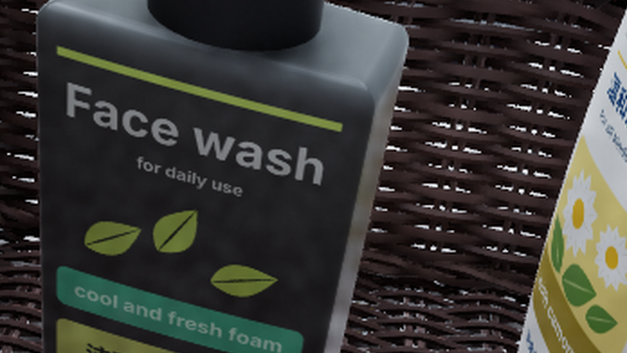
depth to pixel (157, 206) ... 202 mm
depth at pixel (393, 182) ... 305 mm
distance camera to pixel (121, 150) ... 198 mm
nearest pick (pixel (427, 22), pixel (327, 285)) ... pixel (327, 285)
